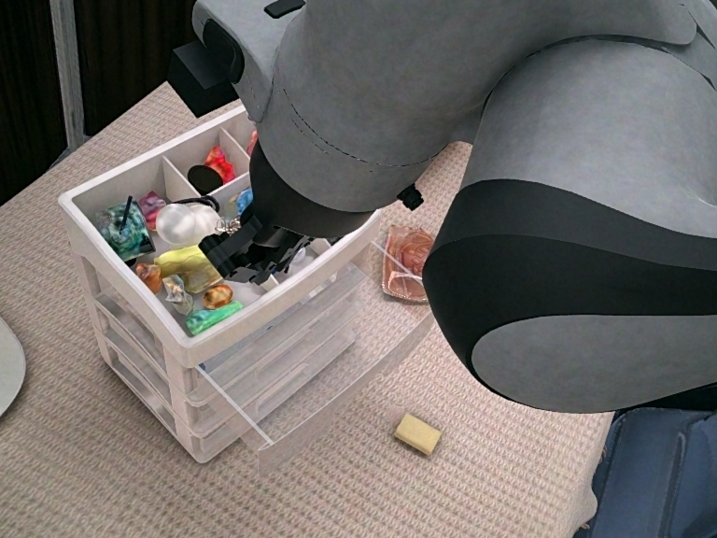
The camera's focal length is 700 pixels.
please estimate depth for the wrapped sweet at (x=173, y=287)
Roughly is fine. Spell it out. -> fifty-two centimetres
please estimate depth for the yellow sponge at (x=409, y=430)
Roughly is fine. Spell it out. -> seventy-one centimetres
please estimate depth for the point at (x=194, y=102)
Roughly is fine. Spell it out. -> thirty-five centimetres
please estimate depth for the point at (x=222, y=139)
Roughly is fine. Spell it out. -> sixty-two centimetres
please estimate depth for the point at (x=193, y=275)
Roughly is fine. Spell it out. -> fifty-six centimetres
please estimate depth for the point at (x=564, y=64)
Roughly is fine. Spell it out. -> twenty-four centimetres
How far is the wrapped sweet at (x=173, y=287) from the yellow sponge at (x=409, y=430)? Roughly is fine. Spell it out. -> thirty centimetres
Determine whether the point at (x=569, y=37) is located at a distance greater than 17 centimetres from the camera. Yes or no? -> yes
